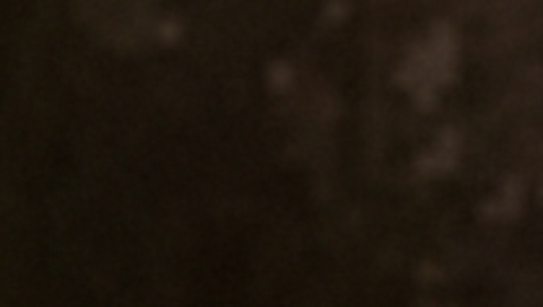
**Question:** Find the distance between the spot at pixel <177, 230> and the spot at pixel <19, 201>. (in meters) A rough figure will do.
**Answer:** Approximately 0.04 m.

**Question:** Looking at this photo, is the spot at pixel <180, 251> or the spot at pixel <435, 165> farther from where the picture was taken?
**Answer:** The spot at pixel <435, 165>.

**Question:** Estimate the camera's range to the spot at pixel <177, 230>. (in meters) A rough figure will do.
**Answer:** Approximately 0.19 m.

**Question:** How far does the camera sit from the spot at pixel <123, 243>? (in meters) A rough figure will do.
**Answer:** Approximately 0.18 m.

**Question:** Is the spot at pixel <19, 201> further away from the camera than the spot at pixel <513, 256>? Answer yes or no.
**Answer:** No.

**Question:** Please report the distance between the lens and the spot at pixel <393, 84>. (in meters) A rough figure will do.
**Answer:** Approximately 0.22 m.

**Question:** Could you work out the distance between the spot at pixel <123, 243> and the spot at pixel <393, 84>? (in meters) A rough figure will do.
**Answer:** Approximately 0.07 m.

